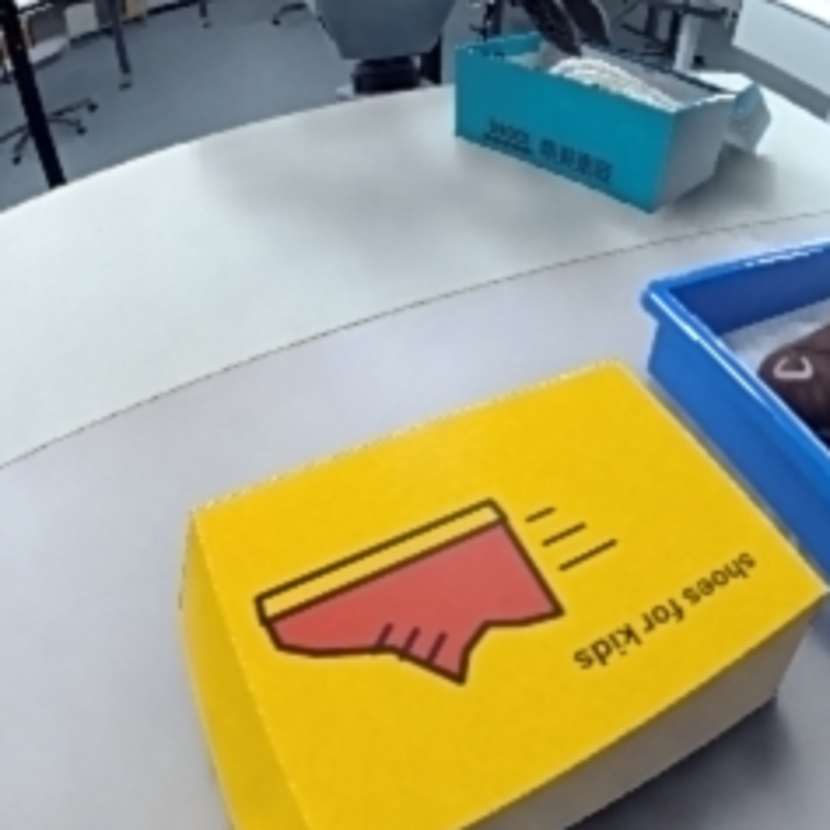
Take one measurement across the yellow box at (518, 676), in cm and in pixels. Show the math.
Real size ≈ 16.1 cm
Opposite edges: (424, 424), (574, 823)
Size in pixels = √((574 - 424)² + (823 - 424)²) = 426 px
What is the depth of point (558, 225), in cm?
48.0
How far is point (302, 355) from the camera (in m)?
0.38
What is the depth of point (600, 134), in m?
0.48
